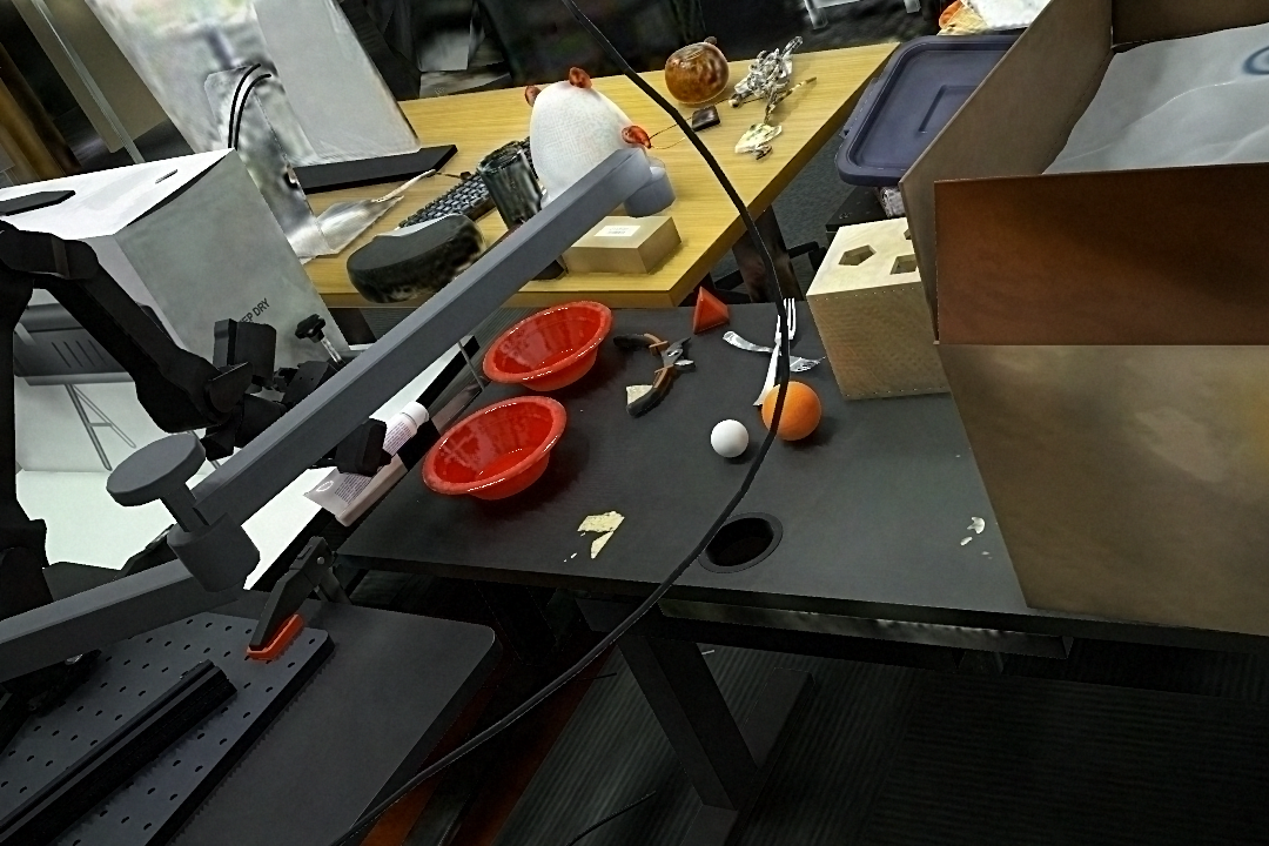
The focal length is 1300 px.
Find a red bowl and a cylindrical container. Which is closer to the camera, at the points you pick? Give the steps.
Red bowl: pixel (539, 350), depth: about 171.7 cm
Cylindrical container: pixel (504, 186), depth: about 195.6 cm
Comparison: 171.7 < 195.6
Closer: red bowl
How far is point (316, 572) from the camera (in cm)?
107.2
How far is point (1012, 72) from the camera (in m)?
1.017
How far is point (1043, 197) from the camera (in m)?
0.831
